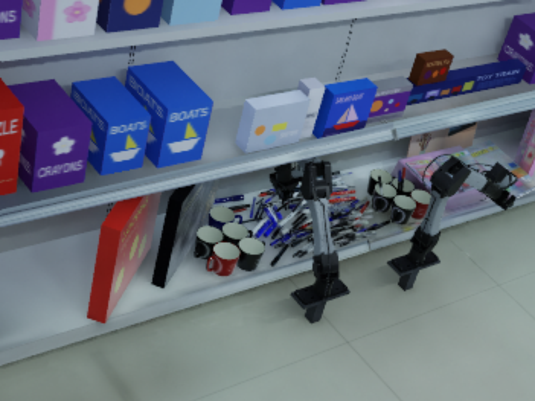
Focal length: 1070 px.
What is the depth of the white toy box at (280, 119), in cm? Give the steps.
True size ≈ 23.4 cm
Opposite edges: (239, 127), (306, 115)
Size in pixels = √((306 - 239)² + (127 - 115)²) = 68 px
Depth = focal length · true size / size in pixels = 1070 · 23.4 / 68 = 368.2 cm
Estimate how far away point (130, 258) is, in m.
3.40
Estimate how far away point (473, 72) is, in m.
4.19
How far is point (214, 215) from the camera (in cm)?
384.7
